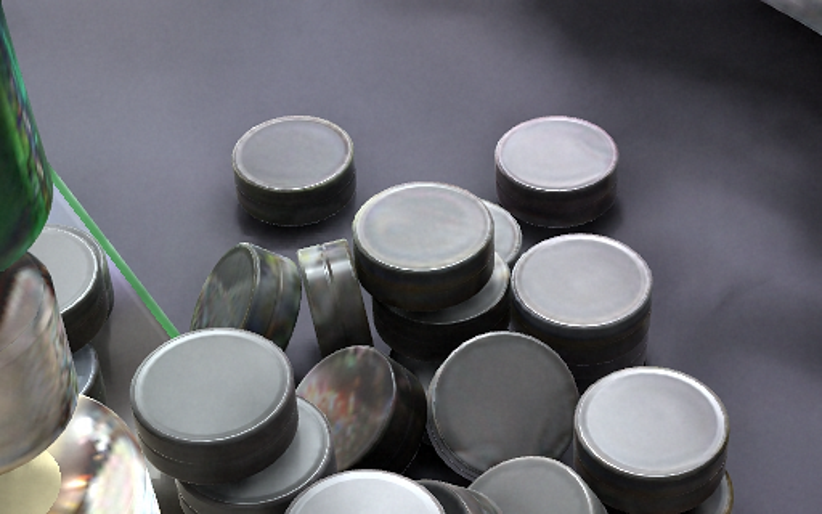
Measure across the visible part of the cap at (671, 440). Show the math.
Actual size ≈ 3.3 cm
Edges: (573, 440), (728, 440)
Size in the image = 728 − 573 = 155 px
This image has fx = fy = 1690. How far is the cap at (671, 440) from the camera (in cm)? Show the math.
Depth = focal length × actual size ÷ size in the image = 1690 × 3.3 ÷ 155 = 36.0 cm
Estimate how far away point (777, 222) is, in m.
0.450
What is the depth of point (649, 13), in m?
0.526
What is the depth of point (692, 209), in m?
0.455
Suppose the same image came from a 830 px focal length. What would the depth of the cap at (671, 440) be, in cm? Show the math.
Depth = focal length × actual size ÷ size in the image = 830 × 3.3 ÷ 155 = 17.7 cm
